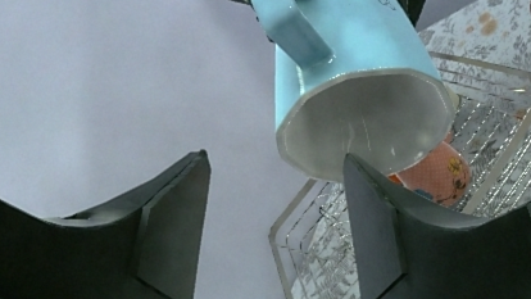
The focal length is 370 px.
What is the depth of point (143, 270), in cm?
7.9
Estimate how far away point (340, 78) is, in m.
0.136
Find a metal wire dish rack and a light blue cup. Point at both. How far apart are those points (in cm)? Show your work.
Metal wire dish rack: pixel (477, 63), depth ≈ 41.5 cm
Light blue cup: pixel (352, 26), depth ≈ 15.2 cm
Gap in the image plane ≈ 21.9 cm
Depth gap = 41.5 - 15.2 = 26.3 cm
Straight-line distance = sqrt(gap in the image plane^2 + depth gap^2) = sqrt(21.9^2 + 26.3^2) = 34.2 cm
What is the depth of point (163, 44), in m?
0.666
